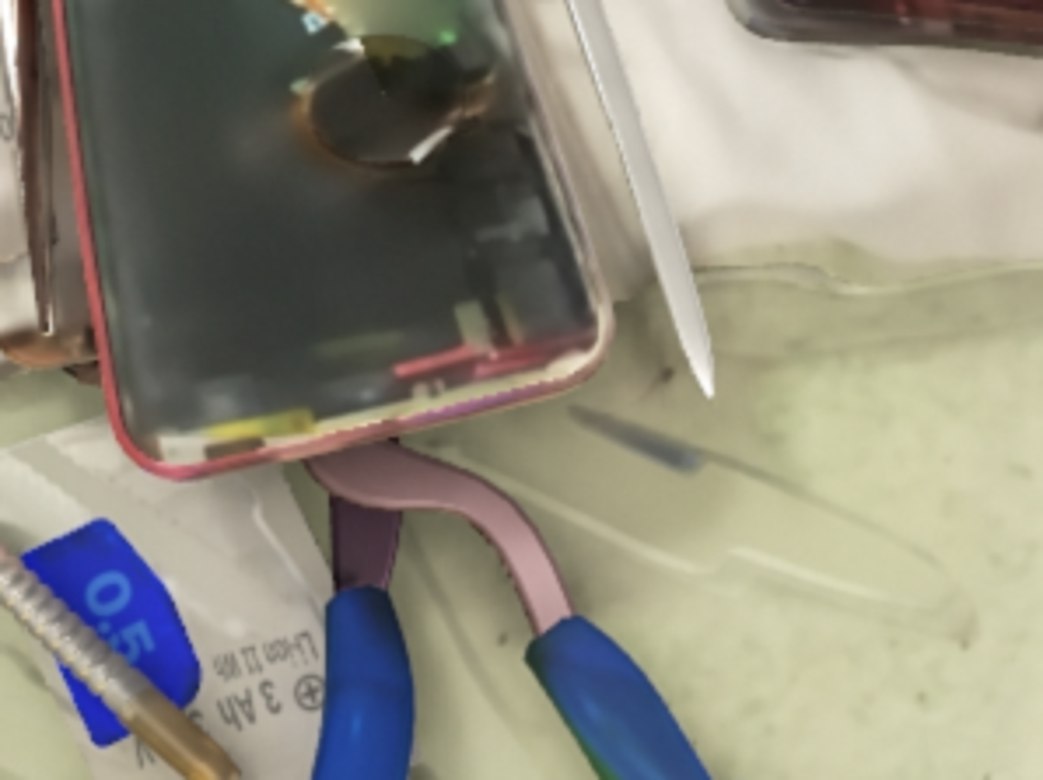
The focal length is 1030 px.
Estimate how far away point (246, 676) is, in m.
0.15
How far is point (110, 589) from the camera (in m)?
0.16
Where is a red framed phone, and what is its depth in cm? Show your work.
Pixel: (362, 43)
Opposite edges: (63, 112), (510, 12)
Size in pixels = √((510 − 63)² + (112 − 12)²) = 458 px
Real size ≈ 7.8 cm
Depth = focal length × real size ÷ size in pixels = 1030 × 7.8 ÷ 458 = 17.5 cm
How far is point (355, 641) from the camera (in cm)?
15.1
